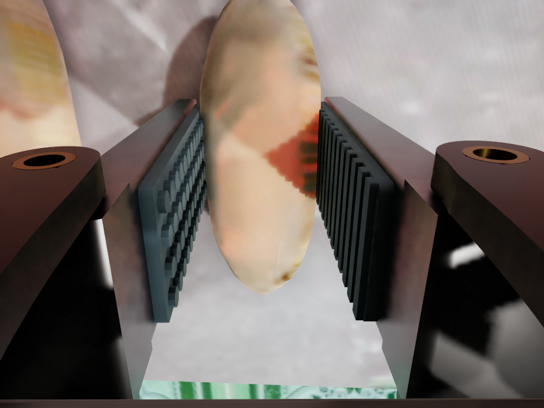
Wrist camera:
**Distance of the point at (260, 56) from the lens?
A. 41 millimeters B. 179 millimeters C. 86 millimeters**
C.

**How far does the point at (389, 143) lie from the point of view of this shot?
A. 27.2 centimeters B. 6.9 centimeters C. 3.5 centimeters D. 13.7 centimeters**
B.

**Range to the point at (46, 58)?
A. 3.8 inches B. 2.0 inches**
A.

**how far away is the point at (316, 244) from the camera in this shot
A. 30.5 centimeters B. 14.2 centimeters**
B.

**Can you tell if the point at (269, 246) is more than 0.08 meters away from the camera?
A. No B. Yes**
B.

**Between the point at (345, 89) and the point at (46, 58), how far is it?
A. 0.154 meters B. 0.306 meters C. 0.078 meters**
C.

